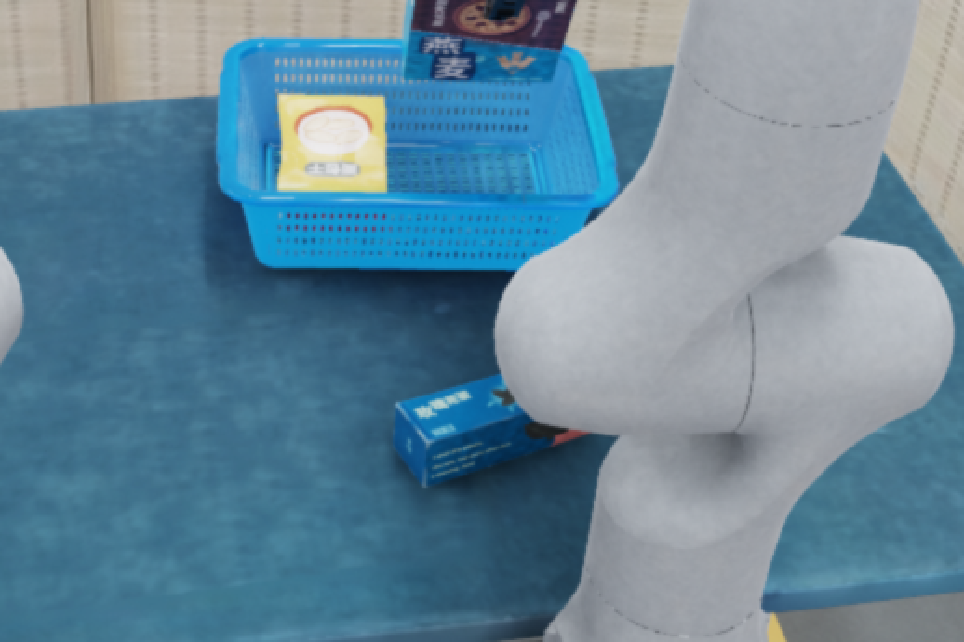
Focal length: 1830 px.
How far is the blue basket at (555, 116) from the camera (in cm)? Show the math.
Real span ≈ 35.2 cm
Edges: (216, 151), (615, 156)
Span in the image = √((615 - 216)² + (156 - 151)²) = 399 px
Depth = focal length · real span / span in the image = 1830 · 35.2 / 399 = 161.4 cm
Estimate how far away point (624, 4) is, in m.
2.420
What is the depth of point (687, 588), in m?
1.082
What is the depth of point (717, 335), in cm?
97.2
